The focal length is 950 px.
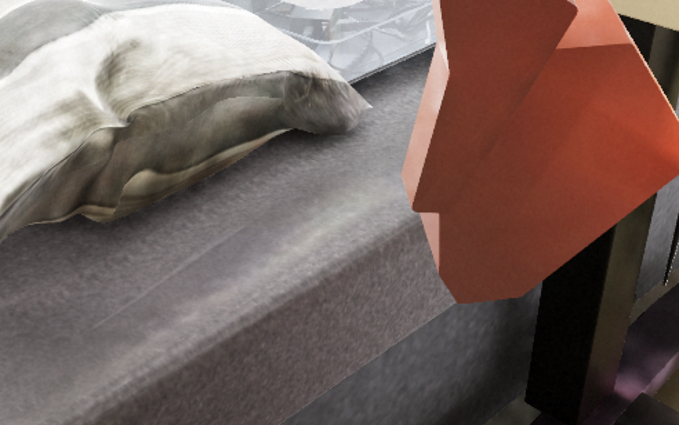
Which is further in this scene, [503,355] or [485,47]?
[503,355]

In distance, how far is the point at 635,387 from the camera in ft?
3.853

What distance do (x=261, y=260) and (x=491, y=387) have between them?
519 mm

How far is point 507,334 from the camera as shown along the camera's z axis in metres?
1.177

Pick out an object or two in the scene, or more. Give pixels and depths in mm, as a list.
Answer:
- grey striped pillow (46, 140): 695 mm

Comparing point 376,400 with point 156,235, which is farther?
point 376,400

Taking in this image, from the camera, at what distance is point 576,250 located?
1.457 ft

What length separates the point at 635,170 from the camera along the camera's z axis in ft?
1.387

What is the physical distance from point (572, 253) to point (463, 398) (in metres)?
0.751

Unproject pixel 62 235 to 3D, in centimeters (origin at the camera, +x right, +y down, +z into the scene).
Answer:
(-24.6, 2.0, 84.6)

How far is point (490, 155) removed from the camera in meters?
0.406

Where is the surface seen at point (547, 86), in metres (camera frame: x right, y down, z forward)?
(0.086, -0.052, 0.391)

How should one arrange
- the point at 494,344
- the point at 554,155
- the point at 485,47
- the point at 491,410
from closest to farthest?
the point at 485,47 < the point at 554,155 < the point at 494,344 < the point at 491,410

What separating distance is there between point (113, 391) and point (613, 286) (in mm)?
571

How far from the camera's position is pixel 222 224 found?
33.46 inches

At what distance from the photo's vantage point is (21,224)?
0.684 metres

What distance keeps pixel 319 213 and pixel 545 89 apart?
481 millimetres

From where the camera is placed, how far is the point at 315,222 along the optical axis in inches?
33.27
